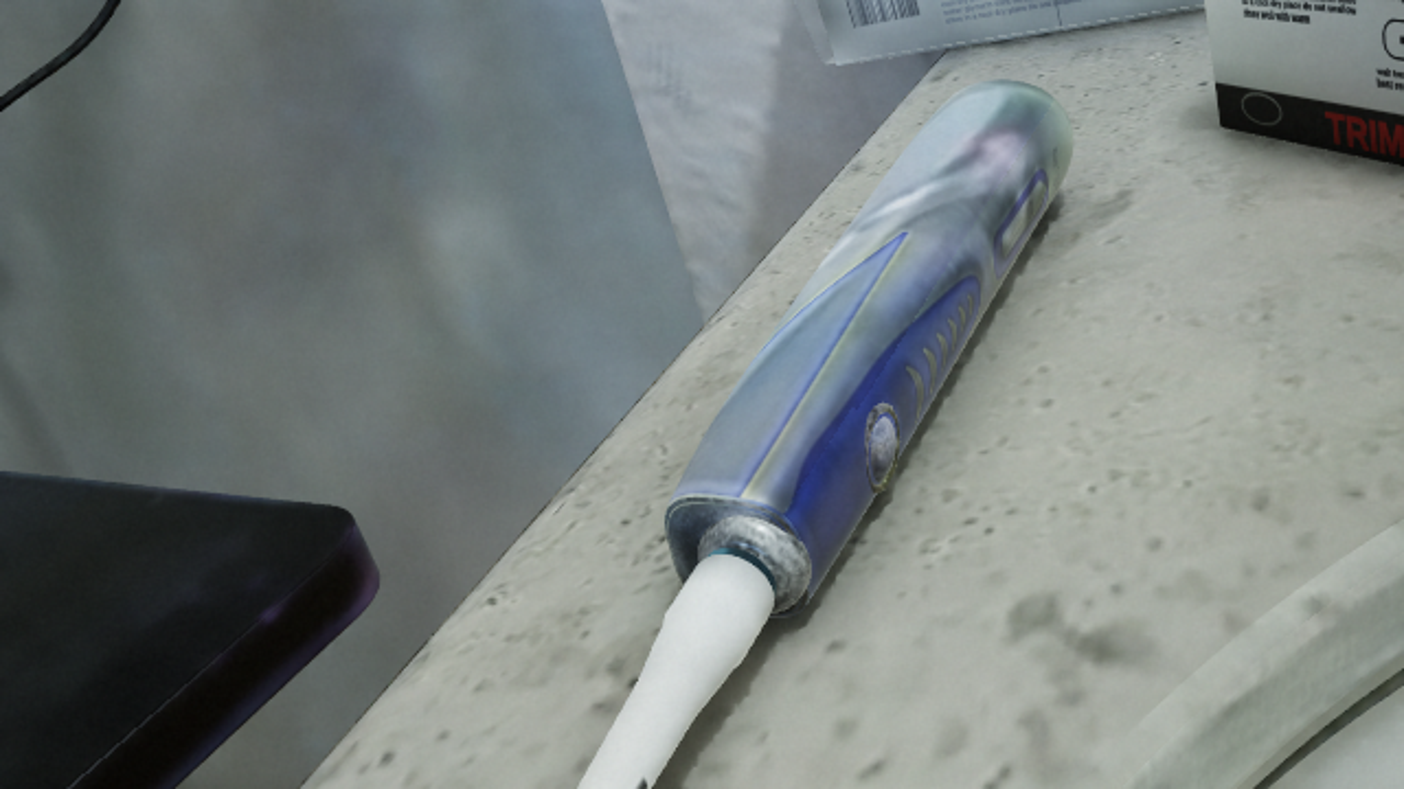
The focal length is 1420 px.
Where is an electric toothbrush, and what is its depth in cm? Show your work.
Position in the image: (810, 382)
Edge pixels: (798, 294), (939, 387)
Size in the image = √((939 − 798)² + (387 − 294)²) = 169 px
Real size ≈ 2.8 cm
Distance from the camera = focal length × real size ÷ size in the image = 1420 × 2.8 ÷ 169 = 23.5 cm
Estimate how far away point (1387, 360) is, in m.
0.220
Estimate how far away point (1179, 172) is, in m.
0.307
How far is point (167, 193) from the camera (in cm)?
96.7
